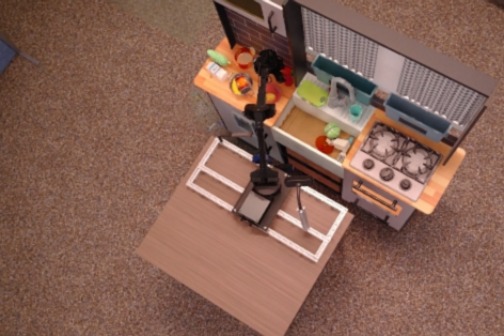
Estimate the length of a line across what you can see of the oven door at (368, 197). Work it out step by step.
Actual size ≈ 31.4 cm
Endpoints: (342, 183), (406, 219)
Size in pixels = √((406 - 342)² + (219 - 183)²) = 73 px
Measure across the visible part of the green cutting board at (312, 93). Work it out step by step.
Actual size ≈ 12.9 cm
Endpoints: (300, 85), (326, 102)
Size in pixels = √((326 - 300)² + (102 - 85)²) = 31 px
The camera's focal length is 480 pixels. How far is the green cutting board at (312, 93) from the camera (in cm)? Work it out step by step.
Distance = focal length · actual size / size in pixels = 480 · 12.9 / 31 = 199.7 cm
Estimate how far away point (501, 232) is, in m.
2.255
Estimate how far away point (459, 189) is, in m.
2.316
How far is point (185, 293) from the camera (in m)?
2.335
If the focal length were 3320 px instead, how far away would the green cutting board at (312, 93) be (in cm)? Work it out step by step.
Distance = focal length · actual size / size in pixels = 3320 · 12.9 / 31 = 1381.5 cm
